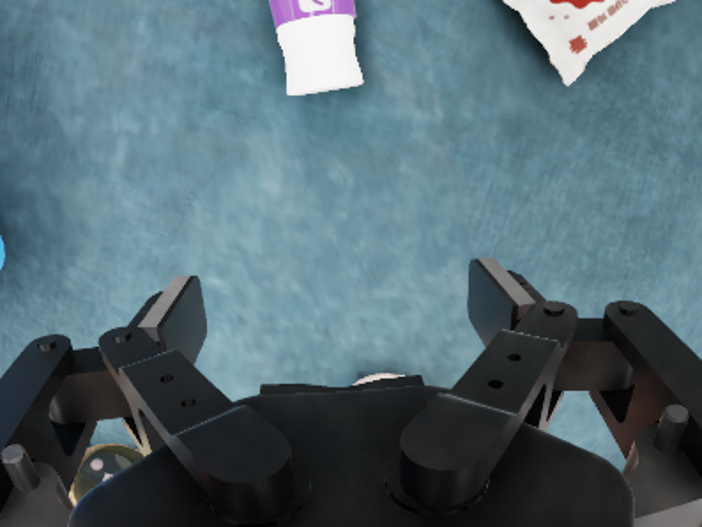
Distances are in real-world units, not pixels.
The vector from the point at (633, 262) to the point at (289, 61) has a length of 226 millimetres.
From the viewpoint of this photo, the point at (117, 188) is 216 millimetres away.
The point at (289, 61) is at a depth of 175 millimetres.
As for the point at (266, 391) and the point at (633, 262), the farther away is the point at (633, 262).
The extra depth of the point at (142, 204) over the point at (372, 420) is 142 millimetres.
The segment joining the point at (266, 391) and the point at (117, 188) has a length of 174 millimetres.
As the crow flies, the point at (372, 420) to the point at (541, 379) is 30 millimetres.
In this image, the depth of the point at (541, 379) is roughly 78 millimetres.
